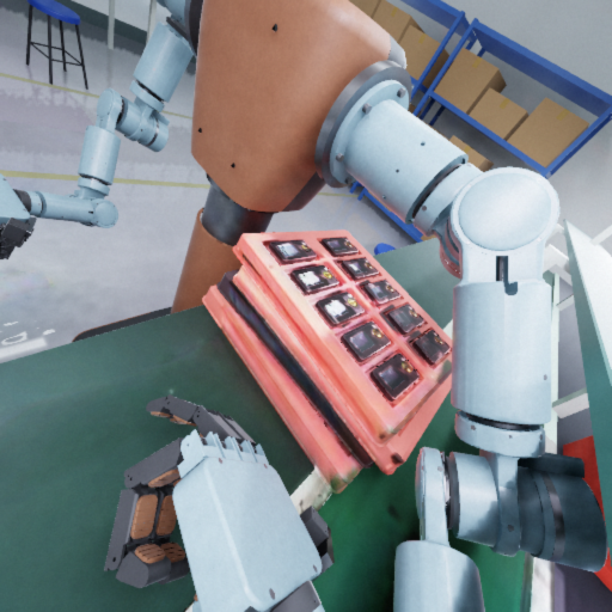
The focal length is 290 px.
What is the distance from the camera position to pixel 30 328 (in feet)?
3.64

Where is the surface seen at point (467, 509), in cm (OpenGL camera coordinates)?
(14.3, -18.0, -25.9)

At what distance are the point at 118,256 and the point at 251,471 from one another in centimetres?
162.1

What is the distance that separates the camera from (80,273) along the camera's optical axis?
4.444ft

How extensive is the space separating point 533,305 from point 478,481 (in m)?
0.17

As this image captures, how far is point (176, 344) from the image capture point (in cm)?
46.3

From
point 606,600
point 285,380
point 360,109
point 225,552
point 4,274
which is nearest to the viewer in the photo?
point 225,552

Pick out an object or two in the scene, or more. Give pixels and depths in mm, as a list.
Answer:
- red tray (348, 378): 401 mm

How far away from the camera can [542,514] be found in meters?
0.25

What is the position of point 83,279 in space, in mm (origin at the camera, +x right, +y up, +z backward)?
(-1017, 123, -1341)

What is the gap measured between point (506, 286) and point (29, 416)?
0.53 m

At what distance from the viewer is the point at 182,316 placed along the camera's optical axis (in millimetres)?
503

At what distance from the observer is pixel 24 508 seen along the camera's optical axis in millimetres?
280

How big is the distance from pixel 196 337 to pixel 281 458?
23.2 centimetres

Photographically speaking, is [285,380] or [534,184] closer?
[534,184]

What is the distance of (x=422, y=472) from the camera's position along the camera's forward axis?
11.25 inches

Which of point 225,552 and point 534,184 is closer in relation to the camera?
point 225,552

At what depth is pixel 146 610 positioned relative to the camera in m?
0.27
